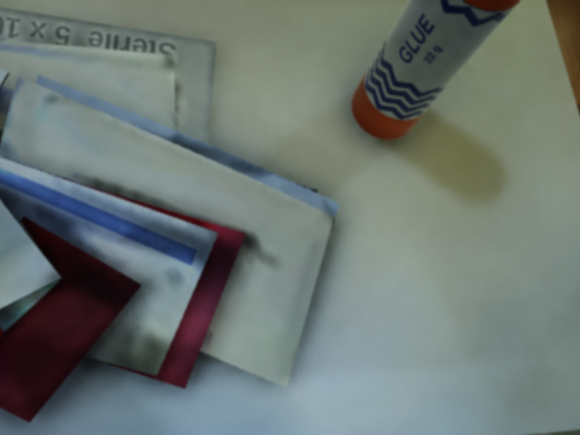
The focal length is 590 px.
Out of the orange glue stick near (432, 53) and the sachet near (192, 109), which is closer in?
the orange glue stick
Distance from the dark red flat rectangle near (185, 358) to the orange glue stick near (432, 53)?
approximately 11.8 centimetres
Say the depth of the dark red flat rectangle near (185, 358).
approximately 18.0 centimetres
